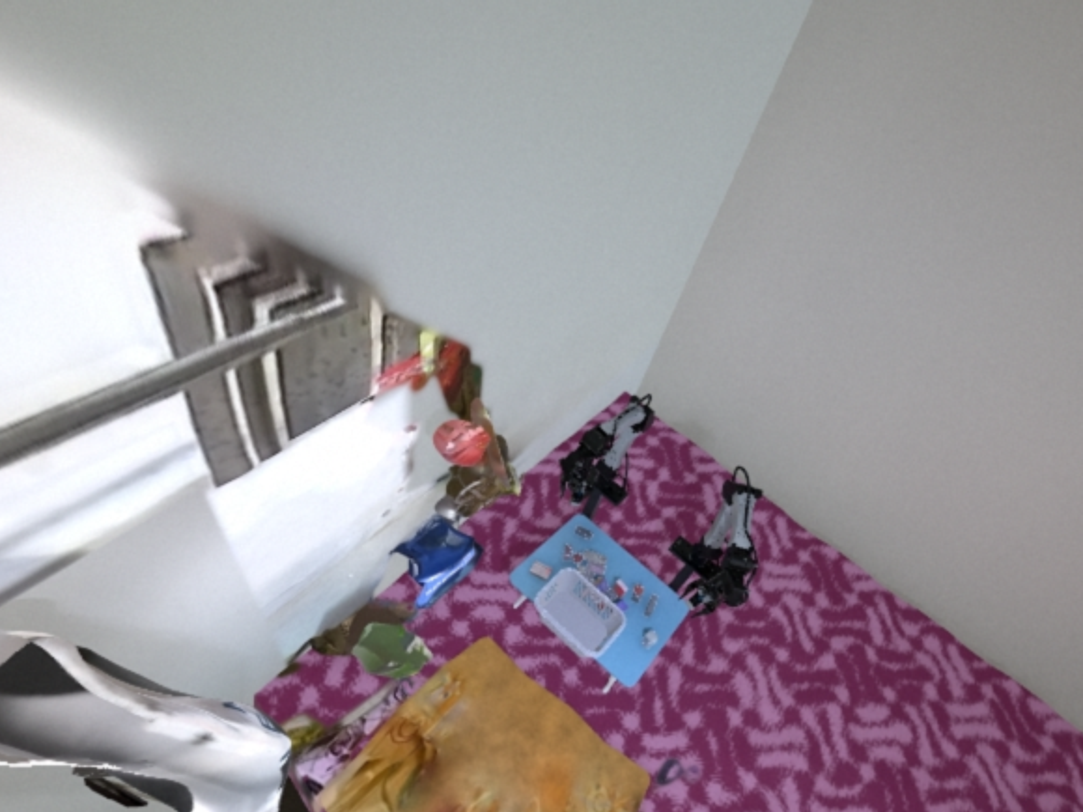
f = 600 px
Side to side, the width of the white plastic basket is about 0.29 m.
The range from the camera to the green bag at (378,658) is 1.87 m.
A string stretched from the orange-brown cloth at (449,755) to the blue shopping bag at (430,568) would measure 0.62 m.
